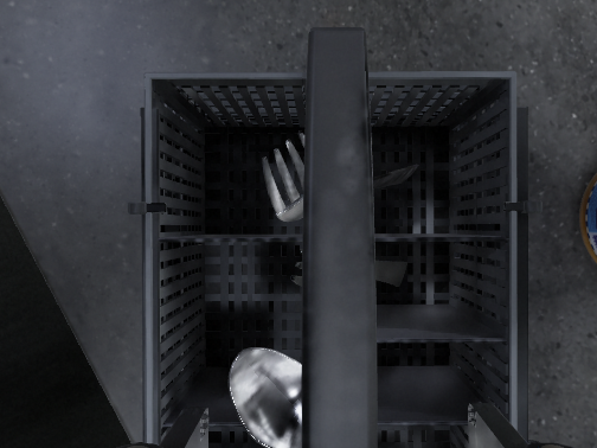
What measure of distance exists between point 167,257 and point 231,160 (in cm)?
10.6

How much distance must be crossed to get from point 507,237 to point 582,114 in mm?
149

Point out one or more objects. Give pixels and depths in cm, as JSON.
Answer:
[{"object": "silver fork", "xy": [296, 206], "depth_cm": 26.2}, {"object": "grey cutlery basket", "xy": [342, 305], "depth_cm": 19.4}]

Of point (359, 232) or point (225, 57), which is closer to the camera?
point (359, 232)

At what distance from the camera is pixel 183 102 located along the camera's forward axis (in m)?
0.340

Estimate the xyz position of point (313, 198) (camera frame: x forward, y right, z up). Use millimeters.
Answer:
(196, 4, 7)

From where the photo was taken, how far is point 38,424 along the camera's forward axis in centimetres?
138.7

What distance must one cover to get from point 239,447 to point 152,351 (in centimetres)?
13.7

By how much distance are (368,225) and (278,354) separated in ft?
0.403

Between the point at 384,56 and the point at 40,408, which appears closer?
the point at 384,56

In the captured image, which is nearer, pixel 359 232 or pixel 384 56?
pixel 359 232

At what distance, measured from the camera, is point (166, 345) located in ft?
1.032

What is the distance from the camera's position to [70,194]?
1.350 feet

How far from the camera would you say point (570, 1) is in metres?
0.403

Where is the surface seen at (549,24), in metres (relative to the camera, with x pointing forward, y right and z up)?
(0.404, 0.138, 0.110)

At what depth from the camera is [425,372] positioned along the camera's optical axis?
39.1cm

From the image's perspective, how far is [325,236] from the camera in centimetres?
19.5

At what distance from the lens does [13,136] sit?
16.20 inches
